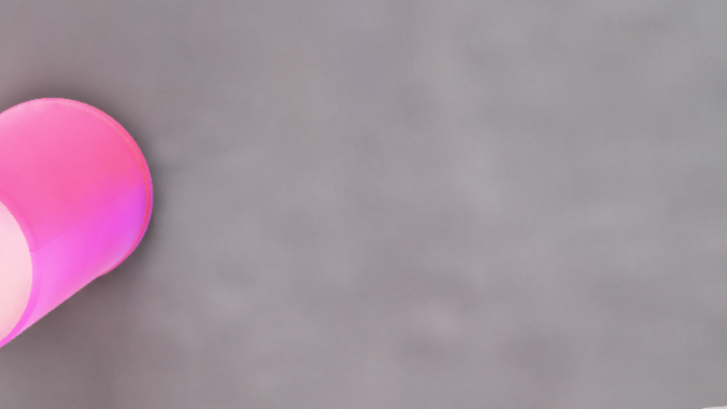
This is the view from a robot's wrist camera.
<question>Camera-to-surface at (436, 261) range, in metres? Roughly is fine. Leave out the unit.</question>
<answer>0.22</answer>
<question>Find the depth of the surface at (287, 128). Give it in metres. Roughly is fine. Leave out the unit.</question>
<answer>0.22</answer>
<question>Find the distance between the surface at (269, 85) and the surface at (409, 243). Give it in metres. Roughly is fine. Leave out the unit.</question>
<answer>0.04</answer>
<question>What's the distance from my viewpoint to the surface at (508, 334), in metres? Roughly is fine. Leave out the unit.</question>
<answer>0.22</answer>
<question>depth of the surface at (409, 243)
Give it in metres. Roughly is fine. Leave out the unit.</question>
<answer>0.22</answer>
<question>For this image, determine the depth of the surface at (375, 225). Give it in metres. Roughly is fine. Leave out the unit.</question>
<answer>0.22</answer>
